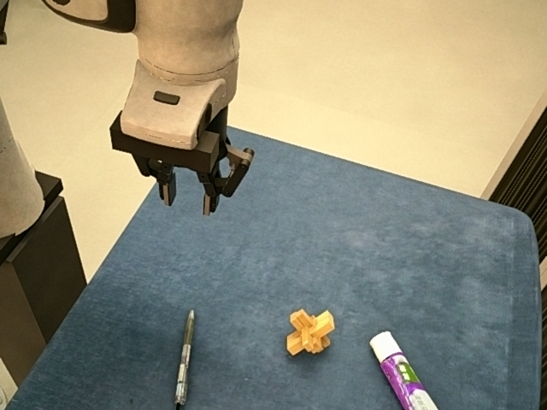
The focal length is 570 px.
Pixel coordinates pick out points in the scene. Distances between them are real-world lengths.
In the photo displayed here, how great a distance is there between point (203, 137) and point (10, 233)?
19.03 inches

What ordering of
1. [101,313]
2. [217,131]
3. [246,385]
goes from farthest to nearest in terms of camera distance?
[101,313], [246,385], [217,131]

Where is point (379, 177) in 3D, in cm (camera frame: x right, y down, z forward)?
(19.0, -5.0, 101.7)

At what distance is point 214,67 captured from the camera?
0.468 metres

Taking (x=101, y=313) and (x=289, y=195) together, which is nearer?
(x=101, y=313)

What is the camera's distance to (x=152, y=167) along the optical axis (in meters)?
0.617

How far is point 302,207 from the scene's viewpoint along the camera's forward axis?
37.40 inches

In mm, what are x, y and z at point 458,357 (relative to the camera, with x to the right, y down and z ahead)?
(259, 214, 791)

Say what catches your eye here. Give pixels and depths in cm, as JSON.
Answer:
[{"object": "wooden cross shaped puzzle", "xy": [310, 334], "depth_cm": 74.2}, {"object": "tube", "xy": [404, 385], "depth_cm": 72.6}]

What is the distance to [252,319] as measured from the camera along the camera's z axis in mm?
800

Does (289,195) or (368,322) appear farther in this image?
(289,195)

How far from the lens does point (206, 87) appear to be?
47.3 centimetres

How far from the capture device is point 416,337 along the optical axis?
80.5cm

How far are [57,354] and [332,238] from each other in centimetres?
43.8

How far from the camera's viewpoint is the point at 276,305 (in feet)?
2.687

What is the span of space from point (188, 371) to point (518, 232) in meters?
0.596

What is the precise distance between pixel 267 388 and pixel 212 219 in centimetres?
29.6

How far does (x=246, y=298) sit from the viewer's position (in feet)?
2.696
